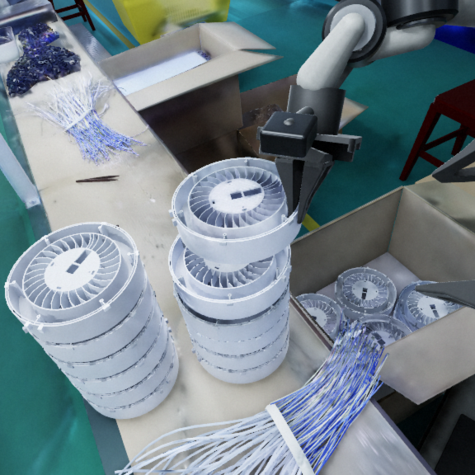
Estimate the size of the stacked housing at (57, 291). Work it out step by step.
Physical span ≈ 15.8 cm
Opposite edges: (13, 312), (139, 253)
Span in pixels = √((139 − 13)² + (312 − 253)²) = 139 px
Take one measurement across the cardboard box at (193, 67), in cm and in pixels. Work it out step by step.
Physical span ≈ 48.0 cm
Opposite edges: (178, 31), (221, 135)
Span in pixels = √((221 − 178)² + (135 − 31)²) = 113 px
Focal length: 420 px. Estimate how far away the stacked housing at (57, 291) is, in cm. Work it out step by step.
Depth = focal length × physical span ÷ span in pixels = 420 × 15.8 ÷ 139 = 47.7 cm
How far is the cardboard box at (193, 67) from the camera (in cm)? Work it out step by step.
Depth = focal length × physical span ÷ span in pixels = 420 × 48.0 ÷ 113 = 178.4 cm
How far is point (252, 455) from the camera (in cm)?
55.9
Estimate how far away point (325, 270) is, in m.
1.165
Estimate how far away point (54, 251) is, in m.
0.544
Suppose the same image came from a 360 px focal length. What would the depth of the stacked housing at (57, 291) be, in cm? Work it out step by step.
Depth = focal length × physical span ÷ span in pixels = 360 × 15.8 ÷ 139 = 40.9 cm
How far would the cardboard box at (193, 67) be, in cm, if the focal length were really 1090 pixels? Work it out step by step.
Depth = focal length × physical span ÷ span in pixels = 1090 × 48.0 ÷ 113 = 463.0 cm
